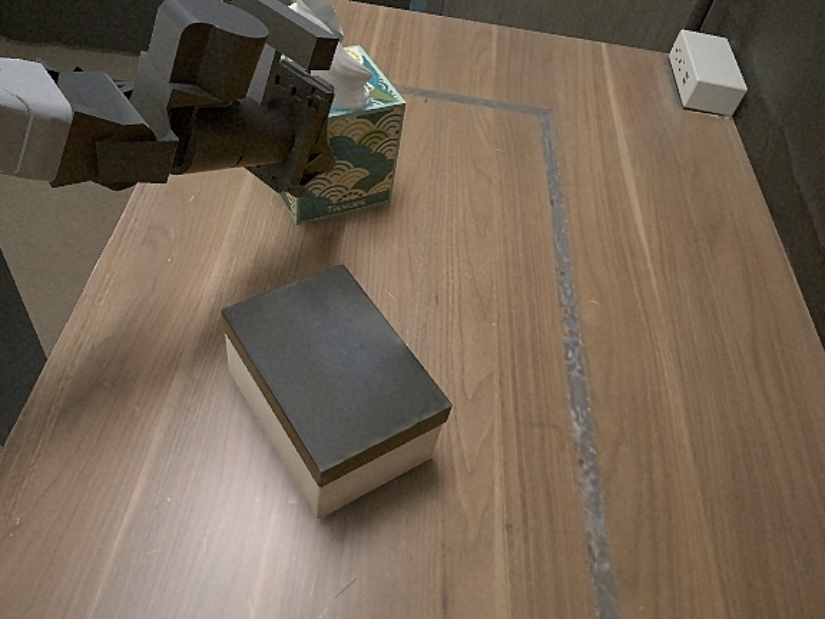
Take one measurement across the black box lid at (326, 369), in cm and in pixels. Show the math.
Actual size ≈ 11.6 cm
Endpoints: (269, 404), (393, 329)
Size in pixels = √((393 - 269)² + (404 - 329)²) = 145 px
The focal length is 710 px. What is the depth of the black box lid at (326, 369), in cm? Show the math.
Depth = focal length · actual size / size in pixels = 710 · 11.6 / 145 = 56.8 cm
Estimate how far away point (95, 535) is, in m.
0.52
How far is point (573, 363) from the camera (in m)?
0.68
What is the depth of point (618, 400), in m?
0.66
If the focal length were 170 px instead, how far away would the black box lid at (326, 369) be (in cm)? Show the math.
Depth = focal length · actual size / size in pixels = 170 · 11.6 / 145 = 13.6 cm
